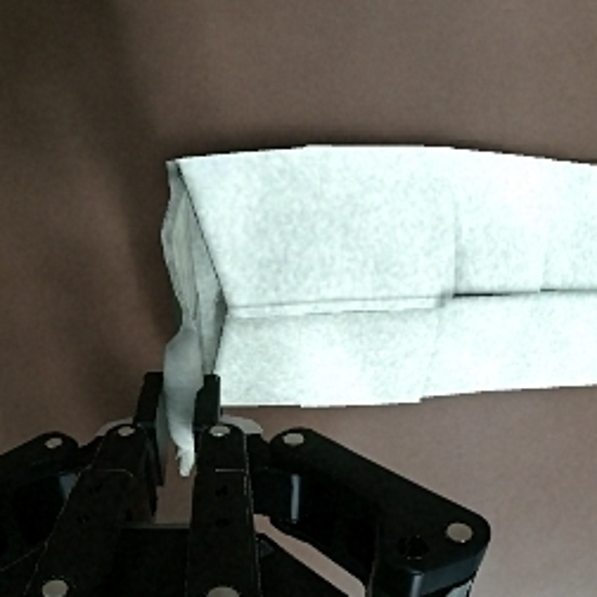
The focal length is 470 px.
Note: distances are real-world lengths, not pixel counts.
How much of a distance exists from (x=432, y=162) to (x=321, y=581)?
0.205m

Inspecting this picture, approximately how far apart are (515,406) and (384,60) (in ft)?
0.824

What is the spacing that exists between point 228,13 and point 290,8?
0.031 m

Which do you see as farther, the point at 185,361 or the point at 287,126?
the point at 287,126

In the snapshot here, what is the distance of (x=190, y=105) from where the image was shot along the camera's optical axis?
22.9 cm

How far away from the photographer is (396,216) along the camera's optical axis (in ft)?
0.761

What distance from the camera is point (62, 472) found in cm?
10.1

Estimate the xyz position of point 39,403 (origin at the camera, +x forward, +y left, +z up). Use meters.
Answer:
(0.322, 0.200, -0.085)

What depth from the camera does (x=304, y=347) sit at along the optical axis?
0.267m

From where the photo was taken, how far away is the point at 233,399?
0.288 meters

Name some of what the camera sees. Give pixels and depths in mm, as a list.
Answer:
- hooded sweatshirt (429,230): 234 mm

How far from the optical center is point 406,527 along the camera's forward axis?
0.268 ft

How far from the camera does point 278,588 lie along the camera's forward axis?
0.071m

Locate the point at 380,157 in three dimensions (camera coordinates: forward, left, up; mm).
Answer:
(226, -42, 69)

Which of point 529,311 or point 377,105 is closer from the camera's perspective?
point 377,105

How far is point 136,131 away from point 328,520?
21.3 cm

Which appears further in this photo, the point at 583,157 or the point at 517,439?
the point at 517,439

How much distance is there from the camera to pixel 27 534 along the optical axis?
98 mm
